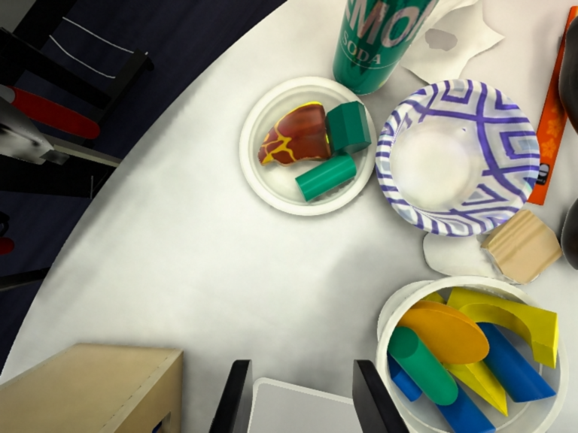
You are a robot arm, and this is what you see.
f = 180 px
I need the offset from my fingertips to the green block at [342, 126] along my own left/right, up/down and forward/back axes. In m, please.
0.046 m right, 0.146 m up and 0.110 m forward
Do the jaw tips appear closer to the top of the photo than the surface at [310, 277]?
no
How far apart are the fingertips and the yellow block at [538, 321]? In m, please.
0.190 m
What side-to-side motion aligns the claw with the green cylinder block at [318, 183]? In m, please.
0.025 m right
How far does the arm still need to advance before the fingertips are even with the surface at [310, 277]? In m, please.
0.135 m
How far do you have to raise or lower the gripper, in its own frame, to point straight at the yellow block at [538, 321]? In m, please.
0.014 m down
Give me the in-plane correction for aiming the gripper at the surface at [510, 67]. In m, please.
0.245 m right and 0.225 m up
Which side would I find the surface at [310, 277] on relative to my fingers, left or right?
right
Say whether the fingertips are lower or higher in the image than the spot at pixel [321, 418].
higher
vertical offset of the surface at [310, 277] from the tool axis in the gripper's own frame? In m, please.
0.016 m down
